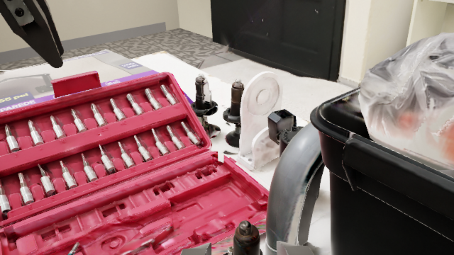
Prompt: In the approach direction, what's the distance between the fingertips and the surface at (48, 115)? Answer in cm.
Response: About 20.3 centimeters

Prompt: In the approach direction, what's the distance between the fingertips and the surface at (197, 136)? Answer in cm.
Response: About 23.9 centimeters

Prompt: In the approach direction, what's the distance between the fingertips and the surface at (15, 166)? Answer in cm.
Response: About 15.2 centimeters

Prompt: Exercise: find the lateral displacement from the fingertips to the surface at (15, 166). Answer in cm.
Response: Left 22.5 centimeters

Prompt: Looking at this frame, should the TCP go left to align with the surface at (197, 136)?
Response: Yes

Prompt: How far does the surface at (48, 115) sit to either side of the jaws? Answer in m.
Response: Left 0.217 meters

